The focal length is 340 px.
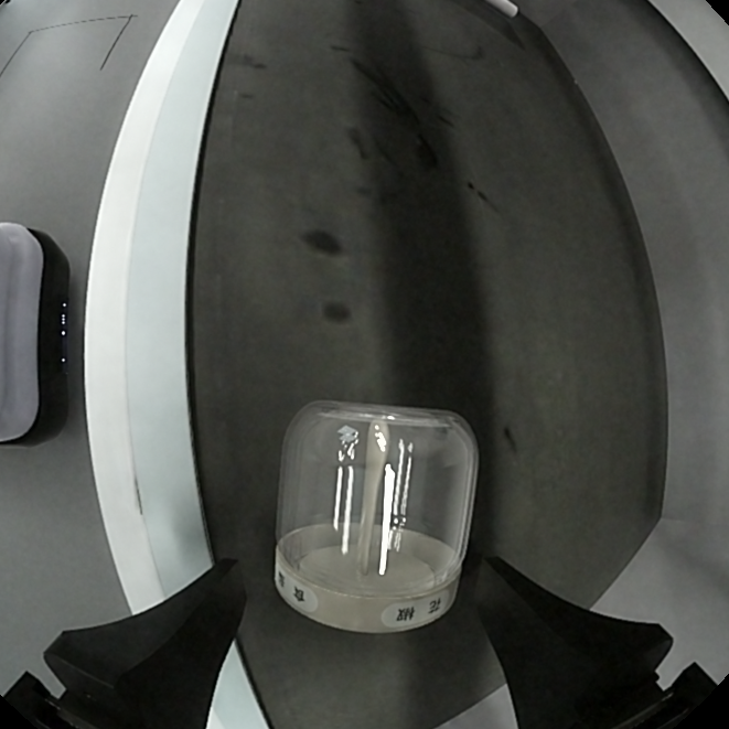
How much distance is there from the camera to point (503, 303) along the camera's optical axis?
240 millimetres

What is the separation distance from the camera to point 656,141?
38.6 centimetres

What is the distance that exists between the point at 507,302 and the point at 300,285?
0.524 ft

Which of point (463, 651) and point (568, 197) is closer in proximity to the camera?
point (463, 651)

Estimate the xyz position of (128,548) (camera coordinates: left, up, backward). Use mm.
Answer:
(110, -89, -118)

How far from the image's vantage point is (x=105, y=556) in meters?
0.706

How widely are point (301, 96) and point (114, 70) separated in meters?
1.516

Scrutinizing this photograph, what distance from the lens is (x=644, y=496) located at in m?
0.387

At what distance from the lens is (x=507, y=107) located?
0.294m

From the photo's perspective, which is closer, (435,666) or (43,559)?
(435,666)

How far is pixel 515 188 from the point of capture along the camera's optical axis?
0.269 metres

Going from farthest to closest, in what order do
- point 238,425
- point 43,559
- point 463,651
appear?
point 43,559 → point 463,651 → point 238,425

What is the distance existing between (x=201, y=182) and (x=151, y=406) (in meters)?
0.117

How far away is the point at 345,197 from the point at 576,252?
0.274 metres

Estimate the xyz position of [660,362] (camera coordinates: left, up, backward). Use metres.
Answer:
(-0.520, -0.003, -0.442)

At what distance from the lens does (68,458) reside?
0.696 meters

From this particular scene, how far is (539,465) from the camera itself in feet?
0.814
